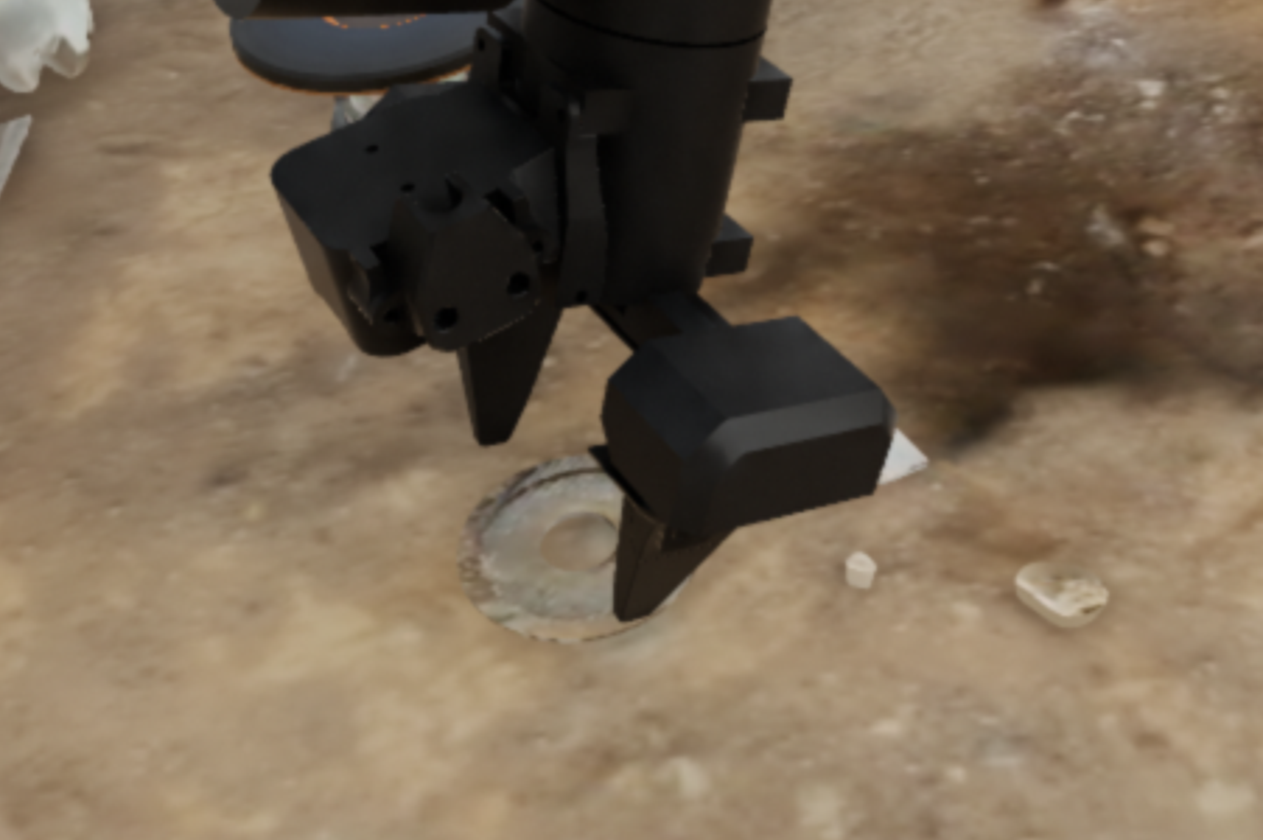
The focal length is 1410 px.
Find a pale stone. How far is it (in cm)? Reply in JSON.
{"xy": [1043, 592], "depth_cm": 40.3}
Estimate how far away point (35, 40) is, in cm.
63.4
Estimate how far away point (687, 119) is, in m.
0.322
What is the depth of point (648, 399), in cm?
31.7
